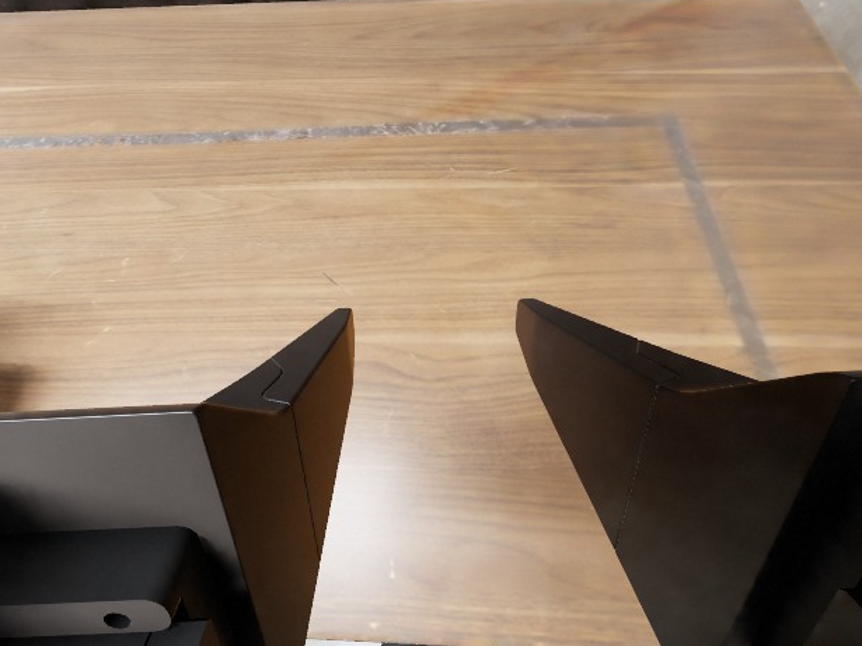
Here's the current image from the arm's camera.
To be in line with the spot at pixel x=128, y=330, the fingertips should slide 26 cm left.
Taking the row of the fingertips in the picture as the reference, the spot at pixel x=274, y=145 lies above it.
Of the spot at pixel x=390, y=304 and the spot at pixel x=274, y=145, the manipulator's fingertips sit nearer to the spot at pixel x=390, y=304.
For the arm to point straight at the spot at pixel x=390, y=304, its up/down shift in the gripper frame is 12 cm down.
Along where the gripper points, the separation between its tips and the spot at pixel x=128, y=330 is 24 cm.
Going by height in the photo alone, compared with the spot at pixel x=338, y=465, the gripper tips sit higher.
